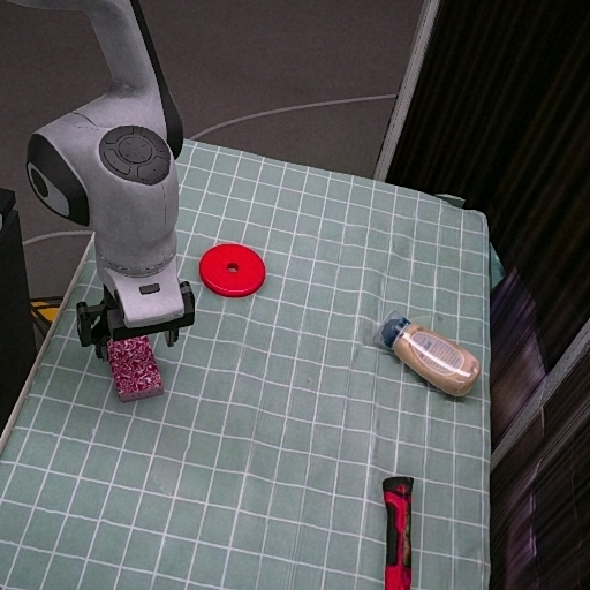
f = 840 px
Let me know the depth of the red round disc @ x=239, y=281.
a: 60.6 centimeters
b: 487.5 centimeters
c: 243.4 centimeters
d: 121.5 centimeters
d
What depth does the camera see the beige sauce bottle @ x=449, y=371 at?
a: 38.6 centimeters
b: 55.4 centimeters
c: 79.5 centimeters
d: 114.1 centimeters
d
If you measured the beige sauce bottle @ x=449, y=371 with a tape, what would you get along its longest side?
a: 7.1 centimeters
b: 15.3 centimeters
b
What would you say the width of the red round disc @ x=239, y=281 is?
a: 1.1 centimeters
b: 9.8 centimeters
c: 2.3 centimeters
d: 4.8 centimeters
b
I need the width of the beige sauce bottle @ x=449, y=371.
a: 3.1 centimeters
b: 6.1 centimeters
b
